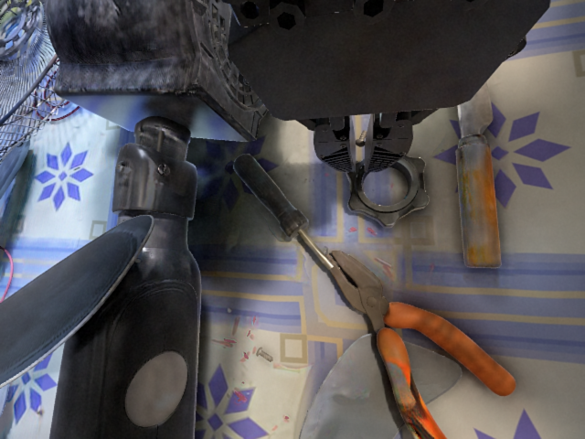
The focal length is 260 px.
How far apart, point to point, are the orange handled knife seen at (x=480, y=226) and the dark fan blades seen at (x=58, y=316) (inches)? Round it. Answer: 11 inches
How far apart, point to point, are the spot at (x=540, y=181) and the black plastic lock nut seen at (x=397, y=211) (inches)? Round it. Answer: 4 inches
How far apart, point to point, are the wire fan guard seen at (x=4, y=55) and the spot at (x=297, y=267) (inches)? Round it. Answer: 20 inches
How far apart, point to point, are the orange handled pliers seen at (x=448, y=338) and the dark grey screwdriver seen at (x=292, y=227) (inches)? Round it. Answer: 5 inches
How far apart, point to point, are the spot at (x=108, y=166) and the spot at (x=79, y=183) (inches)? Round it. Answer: 2 inches
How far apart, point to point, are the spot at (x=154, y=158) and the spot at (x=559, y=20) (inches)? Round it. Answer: 14 inches
